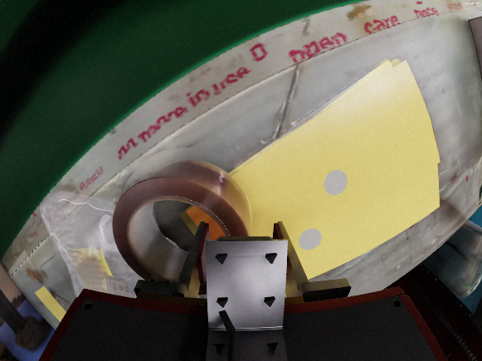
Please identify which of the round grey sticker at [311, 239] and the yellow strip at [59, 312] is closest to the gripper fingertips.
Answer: the round grey sticker
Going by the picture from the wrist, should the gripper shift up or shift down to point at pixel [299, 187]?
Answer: up
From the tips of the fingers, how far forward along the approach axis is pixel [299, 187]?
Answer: 3.9cm
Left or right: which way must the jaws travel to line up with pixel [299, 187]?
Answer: right
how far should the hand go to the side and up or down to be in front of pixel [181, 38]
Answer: 5.6cm to the left, then 16.5cm up
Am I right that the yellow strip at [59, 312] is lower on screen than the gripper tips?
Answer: yes
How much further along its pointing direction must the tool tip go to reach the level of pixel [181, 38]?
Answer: 6.9cm
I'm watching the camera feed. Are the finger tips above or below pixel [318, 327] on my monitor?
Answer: above
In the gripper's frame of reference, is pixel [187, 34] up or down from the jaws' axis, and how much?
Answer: 16.9cm up
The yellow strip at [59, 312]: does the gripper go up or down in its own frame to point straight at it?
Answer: down
